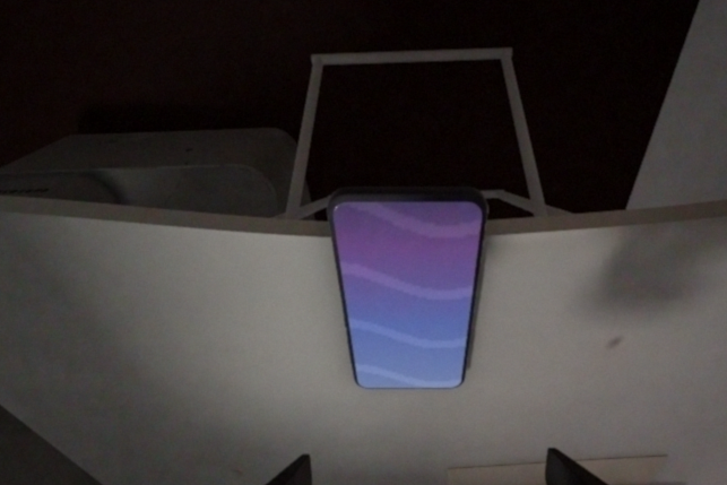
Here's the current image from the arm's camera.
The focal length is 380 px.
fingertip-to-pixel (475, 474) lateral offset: right 4.8cm
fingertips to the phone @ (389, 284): left 1.8cm; up 5.2cm; forward 5.9cm
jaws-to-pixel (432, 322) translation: right 0.4cm; up 2.7cm; forward 7.0cm
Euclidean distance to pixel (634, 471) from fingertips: 28.7cm
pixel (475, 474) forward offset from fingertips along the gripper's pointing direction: 15.5cm
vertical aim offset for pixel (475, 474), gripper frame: down 15.3cm
